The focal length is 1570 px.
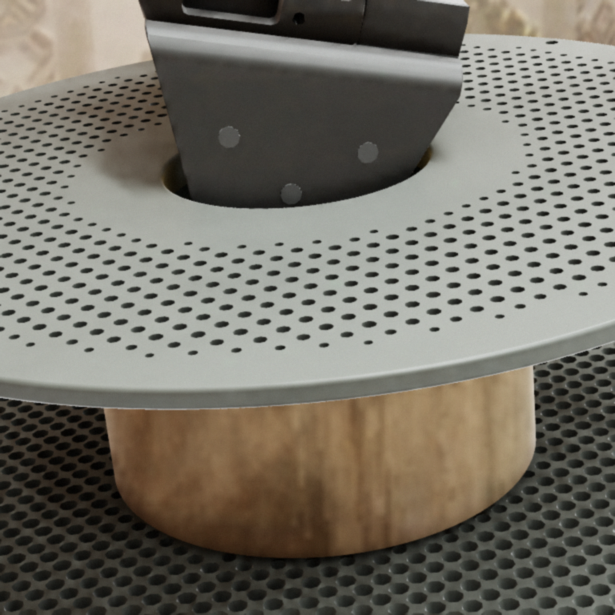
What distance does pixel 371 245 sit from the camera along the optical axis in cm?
26.7

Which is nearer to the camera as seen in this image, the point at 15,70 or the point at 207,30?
the point at 207,30

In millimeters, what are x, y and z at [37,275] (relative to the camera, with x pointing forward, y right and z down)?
(268, -46, -6)

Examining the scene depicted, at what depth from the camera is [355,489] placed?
0.954 ft

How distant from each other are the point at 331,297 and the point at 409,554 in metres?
0.070

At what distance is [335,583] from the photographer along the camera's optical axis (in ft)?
0.948

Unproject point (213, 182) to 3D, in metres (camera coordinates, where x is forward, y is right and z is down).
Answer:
(0.300, -0.018, -0.024)

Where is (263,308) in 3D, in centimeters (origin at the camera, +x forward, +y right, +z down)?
(24.5, -0.7, 0.0)

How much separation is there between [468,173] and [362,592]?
80 millimetres

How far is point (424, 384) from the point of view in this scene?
22.2 cm

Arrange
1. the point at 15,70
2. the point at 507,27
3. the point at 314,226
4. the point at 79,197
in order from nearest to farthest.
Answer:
the point at 314,226, the point at 79,197, the point at 15,70, the point at 507,27

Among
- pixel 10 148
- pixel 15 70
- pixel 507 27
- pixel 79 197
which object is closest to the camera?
pixel 79 197

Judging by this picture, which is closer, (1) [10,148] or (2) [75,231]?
(2) [75,231]

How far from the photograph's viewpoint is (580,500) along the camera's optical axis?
311 mm

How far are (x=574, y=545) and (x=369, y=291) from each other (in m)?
0.078

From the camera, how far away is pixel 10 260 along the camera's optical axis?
0.275 meters

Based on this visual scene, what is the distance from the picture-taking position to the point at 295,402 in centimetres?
22.1

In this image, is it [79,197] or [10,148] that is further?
[10,148]

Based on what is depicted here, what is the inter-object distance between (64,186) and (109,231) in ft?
0.103

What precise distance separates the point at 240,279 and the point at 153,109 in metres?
0.109

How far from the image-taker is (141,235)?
28.1cm

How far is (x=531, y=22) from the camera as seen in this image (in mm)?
725

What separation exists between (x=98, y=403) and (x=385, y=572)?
0.283 ft
